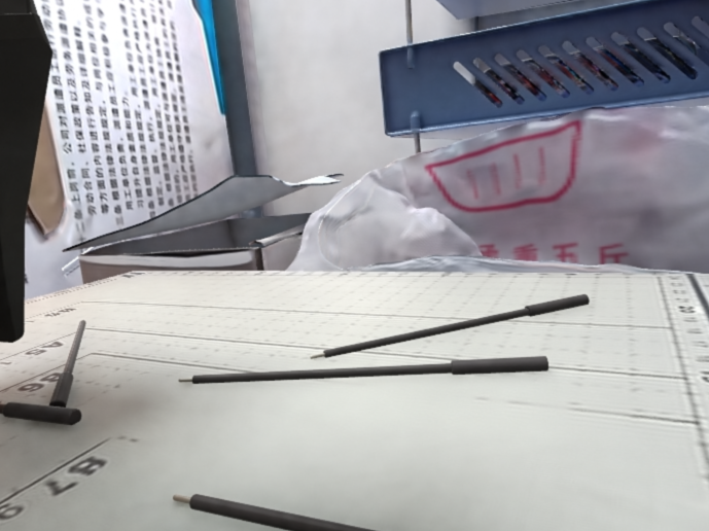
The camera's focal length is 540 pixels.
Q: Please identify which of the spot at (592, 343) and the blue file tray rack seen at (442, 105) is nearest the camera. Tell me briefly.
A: The spot at (592, 343) is closest.
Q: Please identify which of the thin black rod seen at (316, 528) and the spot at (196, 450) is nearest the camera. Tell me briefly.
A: The thin black rod seen at (316, 528) is closest.
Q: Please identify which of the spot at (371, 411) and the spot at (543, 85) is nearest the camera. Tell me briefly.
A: The spot at (371, 411) is closest.
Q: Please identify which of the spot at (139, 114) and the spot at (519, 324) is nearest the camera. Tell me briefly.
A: The spot at (519, 324) is closest.
